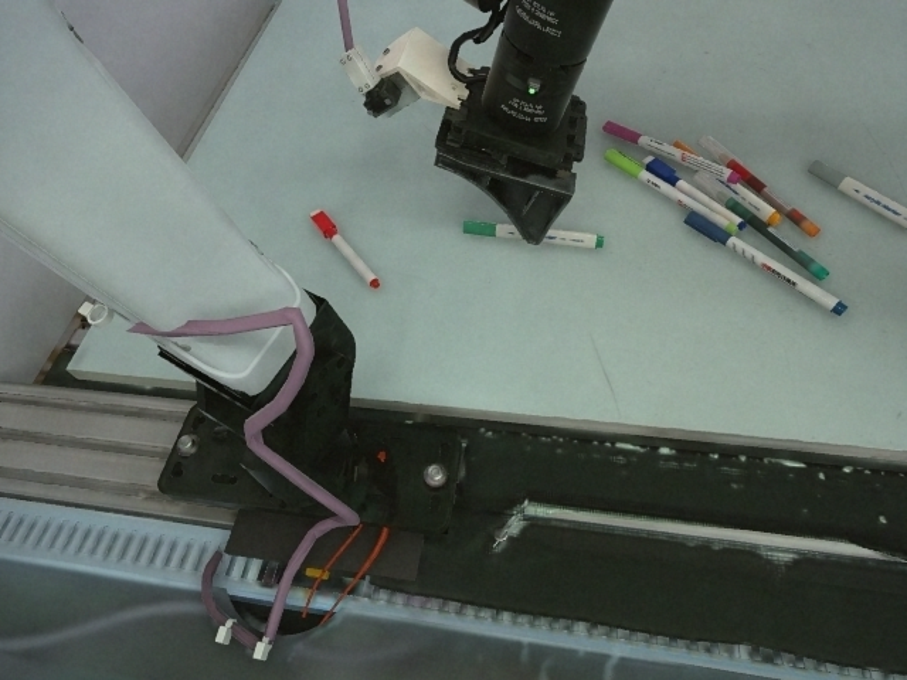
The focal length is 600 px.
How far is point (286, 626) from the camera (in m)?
0.391
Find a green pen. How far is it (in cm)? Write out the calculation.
Pixel: (800, 258)
Opposite edges: (727, 201), (826, 277)
Size in pixels = √((826 - 727)² + (277 - 201)²) = 125 px
True size ≈ 10.2 cm
Depth = focal length · true size / size in pixels = 600 · 10.2 / 125 = 49.0 cm
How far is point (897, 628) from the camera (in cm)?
33.1
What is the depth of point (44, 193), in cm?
16.7
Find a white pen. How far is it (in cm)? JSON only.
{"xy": [577, 240], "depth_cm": 51.1}
